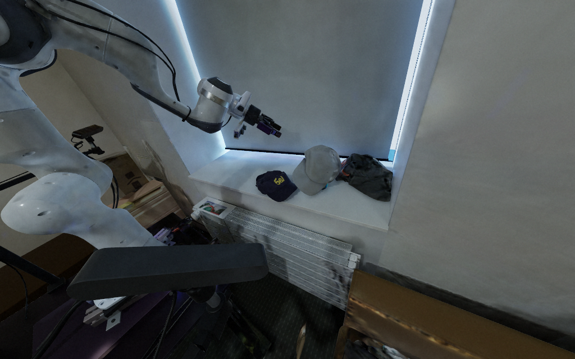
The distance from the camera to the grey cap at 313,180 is 78.3 centimeters.
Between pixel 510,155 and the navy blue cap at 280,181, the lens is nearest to pixel 510,155.
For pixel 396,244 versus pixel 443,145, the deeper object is pixel 396,244.
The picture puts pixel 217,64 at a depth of 101.3 centimeters.
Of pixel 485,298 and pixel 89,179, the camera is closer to pixel 89,179.
